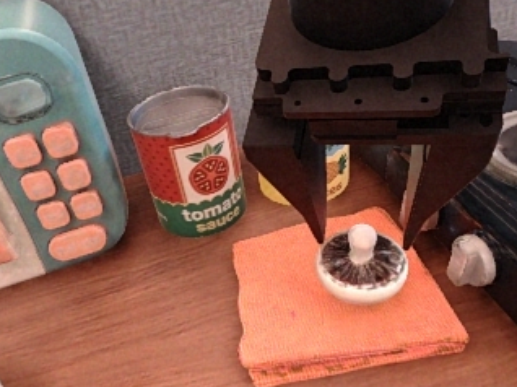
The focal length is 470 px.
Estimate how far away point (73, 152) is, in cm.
27.2
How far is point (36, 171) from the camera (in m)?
0.275
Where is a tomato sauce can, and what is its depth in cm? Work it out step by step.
Location: (192, 205)
Opposite edges: (171, 89), (218, 232)
Span in the image = sqrt((218 - 171)^2 + (232 - 89)^2) = 151 px
Physical span: about 10.2 cm
Distance from the camera = focal length * physical span / span in the image = 470 * 10.2 / 151 = 31.7 cm
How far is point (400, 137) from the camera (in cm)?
15.9
